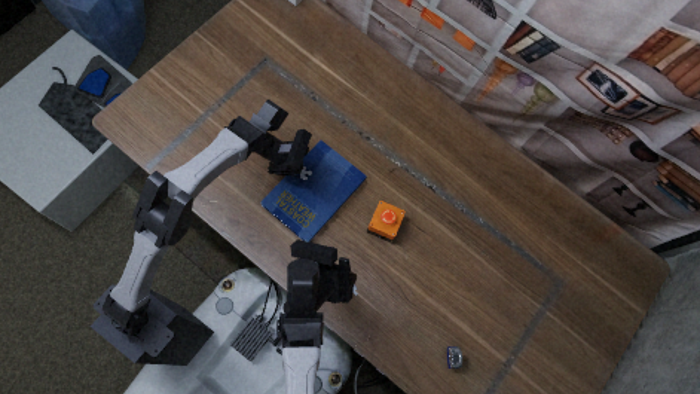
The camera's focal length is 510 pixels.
> Work out how far the blue book at pixel [295, 199] is from the camera's viewpoint.
A: 11.3 ft B: 18.1 ft C: 7.0 ft D: 4.4 ft
D
> Depth comparison between the spot at [616, 387] and the spot at [262, 79]: which is farther?
A: the spot at [616, 387] B: the spot at [262, 79]
B
> From where this photo was taken, how far away is the spot at [195, 287]?
A: 6.9 ft B: 10.9 ft
A
> How much extra depth does the spot at [67, 162] have over the emergency stop button at pixel [390, 214]?
A: 2.1 ft B: 1.3 ft
A
> Find the distance between the spot at [501, 388] and the camera.
A: 8.6 ft B: 4.1 ft C: 1.9 ft D: 0.9 ft
B
